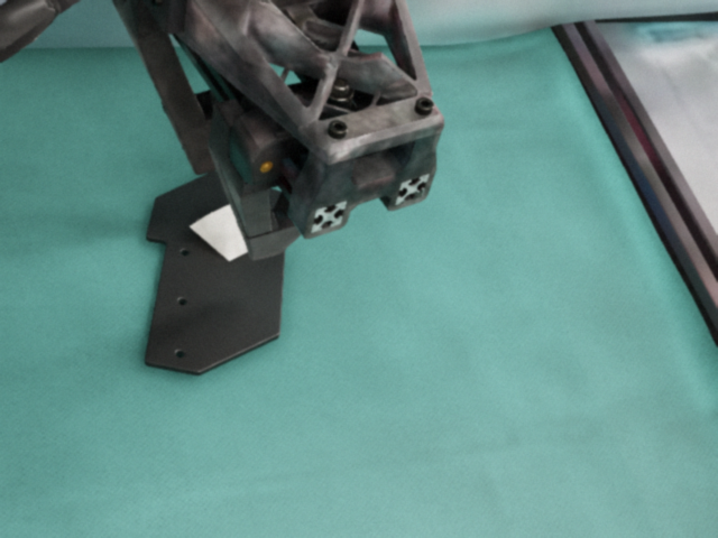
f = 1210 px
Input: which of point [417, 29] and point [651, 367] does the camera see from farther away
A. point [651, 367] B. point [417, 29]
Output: B
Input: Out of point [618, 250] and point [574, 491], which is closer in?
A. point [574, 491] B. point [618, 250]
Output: A
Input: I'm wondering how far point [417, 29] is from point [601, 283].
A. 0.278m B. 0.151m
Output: B
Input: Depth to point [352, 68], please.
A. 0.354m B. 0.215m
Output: A
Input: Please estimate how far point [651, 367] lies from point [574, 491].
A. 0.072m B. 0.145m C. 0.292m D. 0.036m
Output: A
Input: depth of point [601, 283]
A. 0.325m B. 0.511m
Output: B
